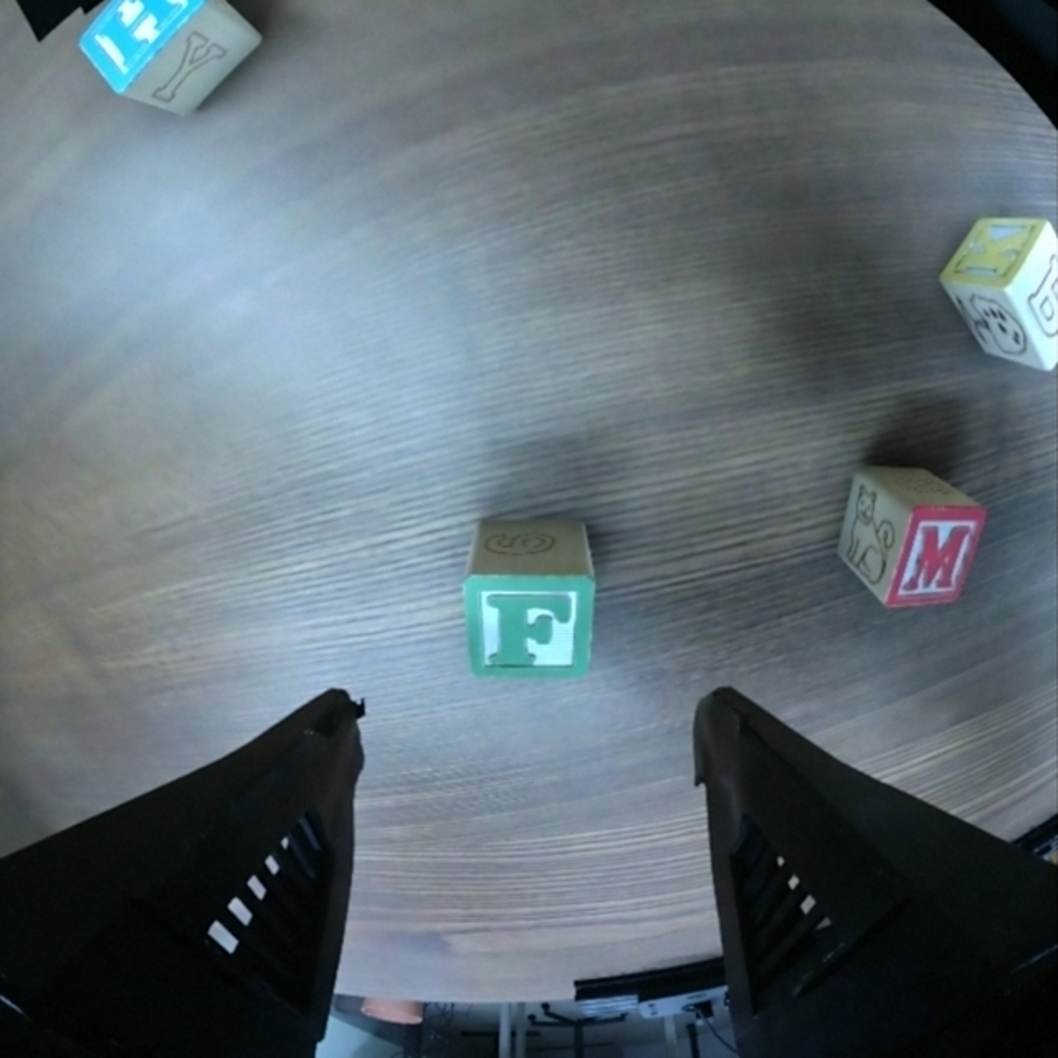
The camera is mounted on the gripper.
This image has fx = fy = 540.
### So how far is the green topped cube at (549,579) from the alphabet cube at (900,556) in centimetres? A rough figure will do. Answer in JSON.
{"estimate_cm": 9}

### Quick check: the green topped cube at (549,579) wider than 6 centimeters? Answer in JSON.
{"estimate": false}

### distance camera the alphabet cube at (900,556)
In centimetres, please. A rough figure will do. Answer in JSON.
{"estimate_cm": 12}

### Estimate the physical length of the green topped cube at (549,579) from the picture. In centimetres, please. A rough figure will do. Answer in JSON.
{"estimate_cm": 4}

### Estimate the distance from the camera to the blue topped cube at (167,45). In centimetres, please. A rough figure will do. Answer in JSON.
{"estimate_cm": 6}

